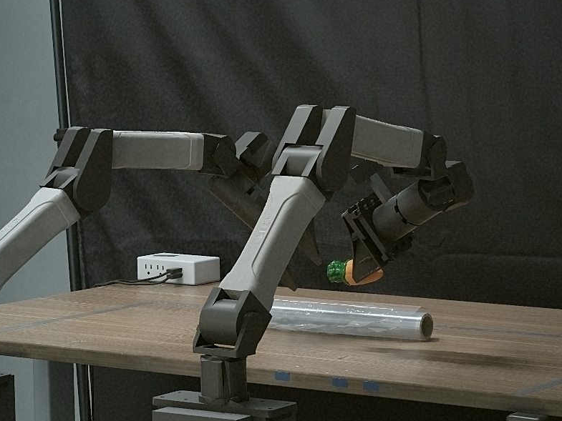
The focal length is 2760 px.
**Estimate the distance between the camera and the white box seen at (165, 265). Measure in m.**
5.01 m

**So how far away from us is pixel (310, 247) in this picture? Measure in m.**
4.37 m

**Please tell me the depth of pixel (374, 5) as seen from the camera. Measure in m.**
4.81 m

**Work out how far pixel (112, 343) is from the white box seen at (165, 265). Measure in m.**
0.69 m

**Can you measure pixel (250, 174) to pixel (374, 5)? Measure in m.**
0.58 m

**From where this photo was taken, how far away is pixel (543, 140)? Measure in m.**
4.63 m

